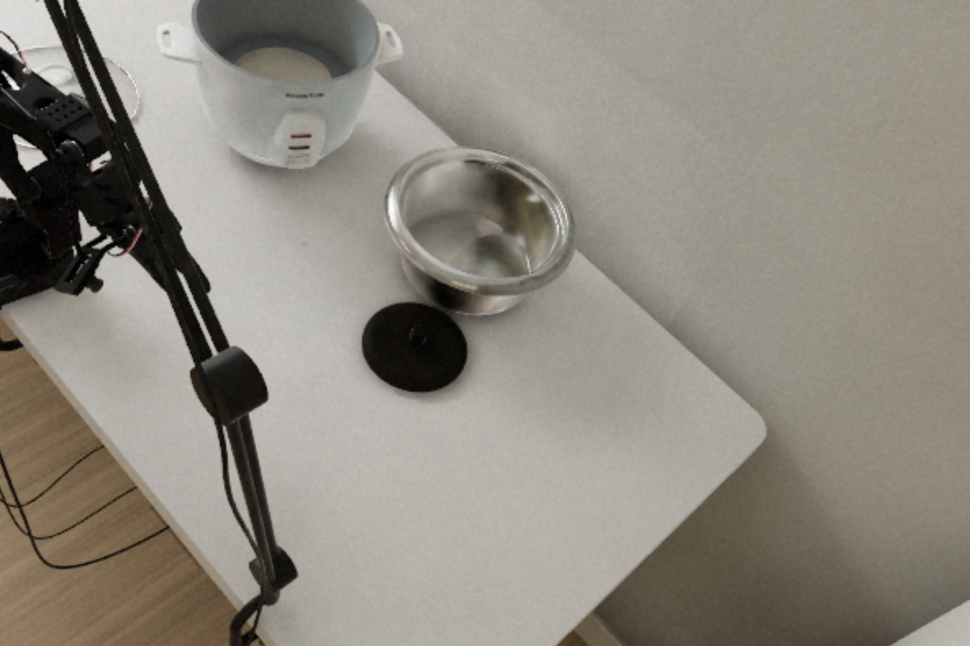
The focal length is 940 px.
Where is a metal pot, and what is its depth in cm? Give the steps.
Location: (485, 207)
Endpoints: (441, 147), (518, 301)
Size in pixels = √((518 − 441)² + (301 − 147)²) = 172 px
Actual size ≈ 20.8 cm
Distance = focal length × actual size / size in pixels = 940 × 20.8 / 172 = 113.7 cm
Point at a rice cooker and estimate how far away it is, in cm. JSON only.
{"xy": [248, 86], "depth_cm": 104.4}
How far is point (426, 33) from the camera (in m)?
1.234
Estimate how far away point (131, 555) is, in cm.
161.4
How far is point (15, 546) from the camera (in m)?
1.578
